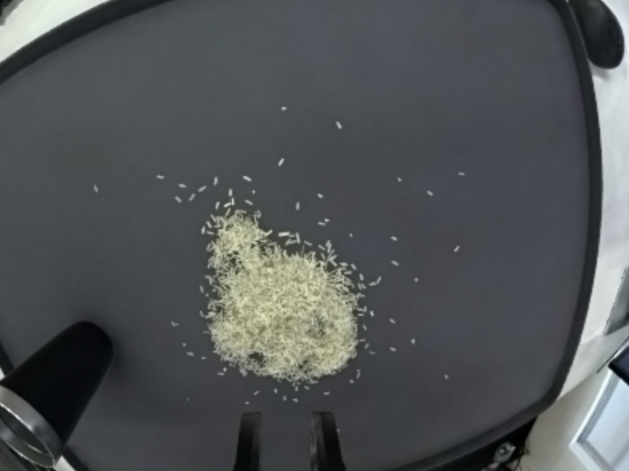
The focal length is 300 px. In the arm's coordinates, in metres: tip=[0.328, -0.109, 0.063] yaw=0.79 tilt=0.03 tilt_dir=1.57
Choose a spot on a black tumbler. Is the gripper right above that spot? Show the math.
Black tumbler: pixel (42, 423)
Where the gripper would land: (278, 278)
Offset right in the image ≈ -0.159 m
Offset up in the image ≈ -0.068 m
Image right, in the arm's axes = (cos(yaw), sin(yaw)) = (cos(0.79), sin(0.79)) = (0.704, 0.710)
Image up, in the arm's axes = (-sin(yaw), cos(yaw)) = (-0.710, 0.704)
Move = offset right × image right + offset up × image up = -0.159 × (0.704, 0.710) + (-0.068) × (-0.710, 0.704) = (-0.064, -0.161) m
Goal = tip + move = (0.328, -0.109) + (-0.064, -0.161) = (0.264, -0.270) m
Distance to move = √((-0.064)² + (-0.161)²) = 0.173 m
Lined up (within 0.02 m)? 0.173 ≥ 0.02, so no
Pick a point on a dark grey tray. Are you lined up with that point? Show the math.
Dark grey tray: pixel (151, 104)
Where the gripper would land: (278, 278)
Offset right in the image ≈ -0.101 m
Offset up in the image ≈ 0.138 m
Image right, in the arm's axes = (cos(yaw), sin(yaw)) = (cos(0.79), sin(0.79)) = (0.704, 0.710)
Image up, in the arm's axes = (-sin(yaw), cos(yaw)) = (-0.710, 0.704)
Move = offset right × image right + offset up × image up = -0.101 × (0.704, 0.710) + 0.138 × (-0.710, 0.704) = (-0.169, 0.025) m
Goal = tip + move = (0.328, -0.109) + (-0.169, 0.025) = (0.159, -0.084) m
Distance to move = √((-0.169)² + 0.025²) = 0.171 m
Lined up (within 0.02 m)? 0.171 ≥ 0.02, so no
